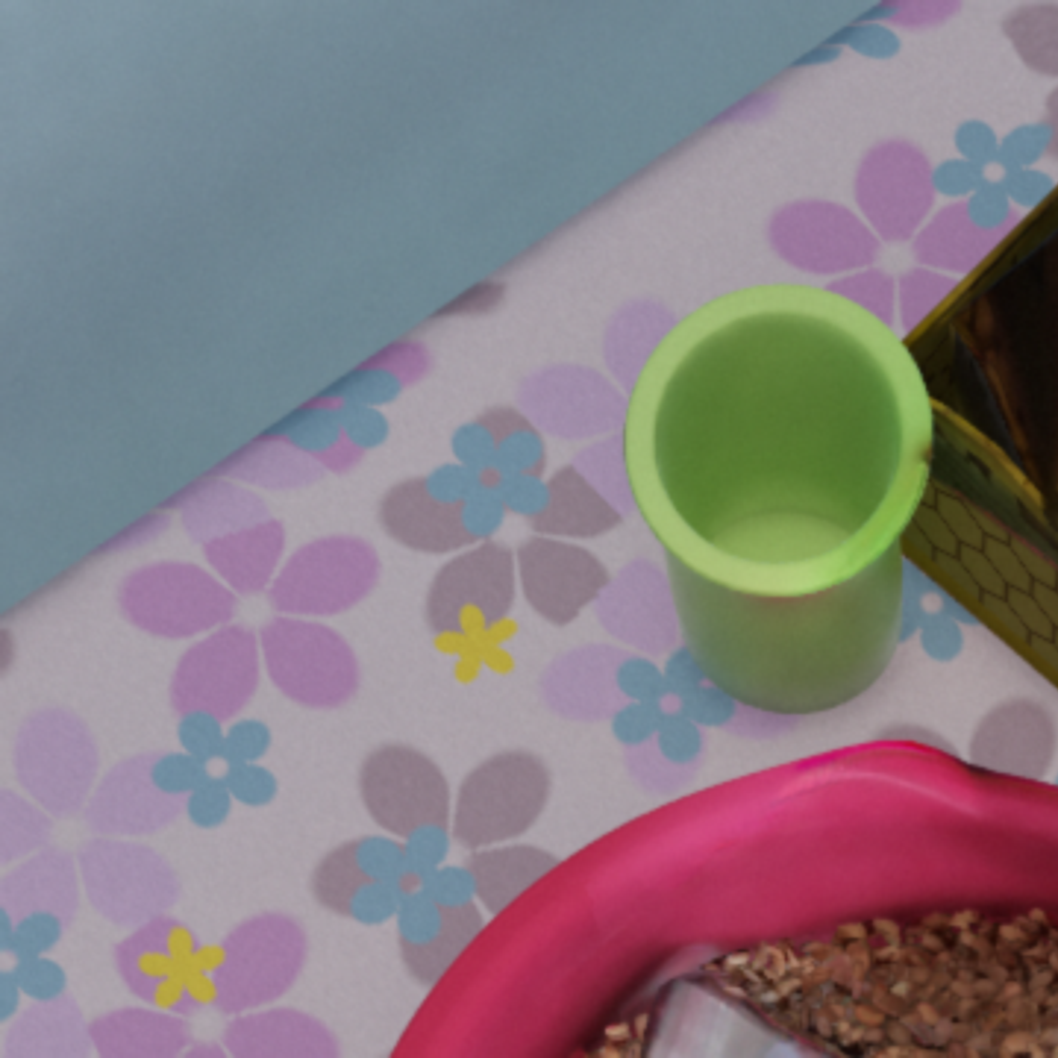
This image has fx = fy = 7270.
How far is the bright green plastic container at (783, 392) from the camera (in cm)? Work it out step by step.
Actual size ~ 11.2 cm
Edges: (626, 470), (909, 520)
Size in pixels = sqrt((909 - 626)**2 + (520 - 470)**2) = 287 px
Distance = focal length * actual size / size in pixels = 7270 * 11.2 / 287 = 283.7 cm
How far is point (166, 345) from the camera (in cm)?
323.8
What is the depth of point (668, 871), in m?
2.737
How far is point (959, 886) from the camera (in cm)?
279.1
